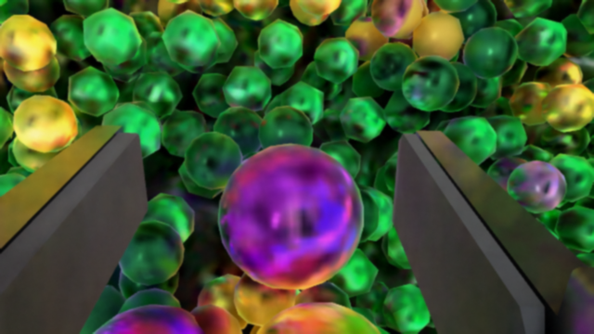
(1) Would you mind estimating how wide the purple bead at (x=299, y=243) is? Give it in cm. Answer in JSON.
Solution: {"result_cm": 2.8}
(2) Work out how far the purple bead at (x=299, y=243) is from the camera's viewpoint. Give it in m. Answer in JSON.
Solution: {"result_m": 0.082}
